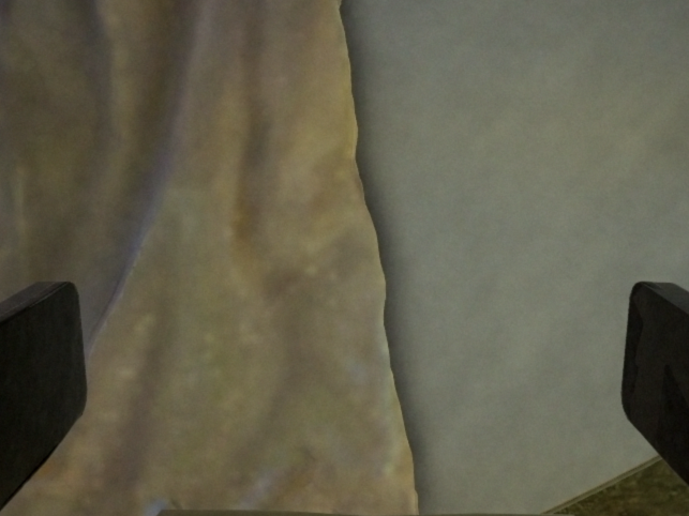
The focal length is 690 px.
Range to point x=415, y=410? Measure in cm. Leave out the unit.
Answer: 23.0
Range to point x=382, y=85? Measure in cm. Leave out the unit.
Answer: 20.7
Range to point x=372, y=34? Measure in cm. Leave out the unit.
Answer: 20.3
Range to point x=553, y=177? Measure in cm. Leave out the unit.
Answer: 21.2
